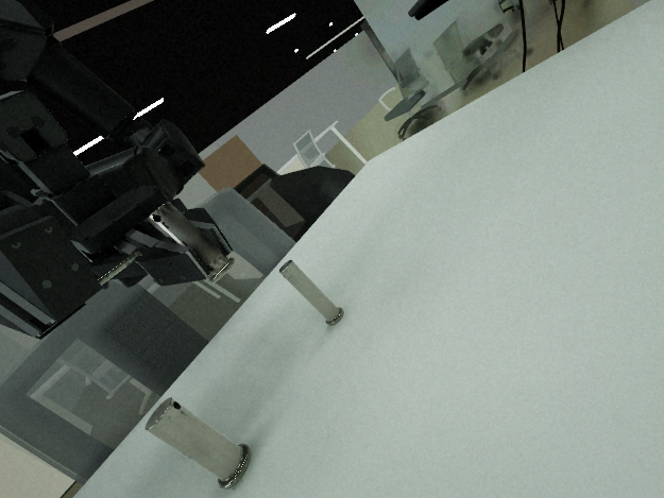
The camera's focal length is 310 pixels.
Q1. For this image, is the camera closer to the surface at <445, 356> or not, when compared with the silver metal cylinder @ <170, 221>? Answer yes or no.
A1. Yes

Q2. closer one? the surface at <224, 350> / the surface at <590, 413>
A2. surface at <590, 413>

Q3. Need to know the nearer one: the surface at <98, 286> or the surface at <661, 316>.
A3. surface at <661, 316>

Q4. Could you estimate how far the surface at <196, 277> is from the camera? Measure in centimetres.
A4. 22.9

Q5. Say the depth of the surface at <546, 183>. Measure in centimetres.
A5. 21.2

